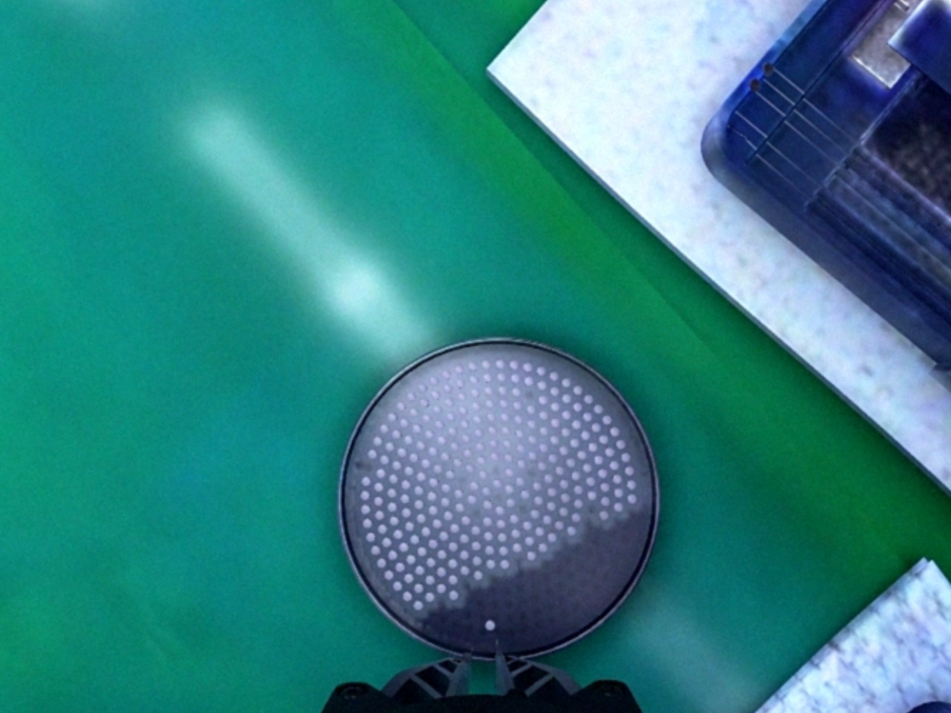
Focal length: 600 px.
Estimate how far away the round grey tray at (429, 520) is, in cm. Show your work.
Actual size ~ 10.2 cm
Edge pixels: (336, 499), (660, 499)
Size in the image = 660 - 336 = 324 px
Depth = focal length * actual size / size in the image = 600 * 10.2 / 324 = 18.9 cm
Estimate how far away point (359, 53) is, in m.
0.200
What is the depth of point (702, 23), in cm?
19.9
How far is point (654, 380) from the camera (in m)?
0.197
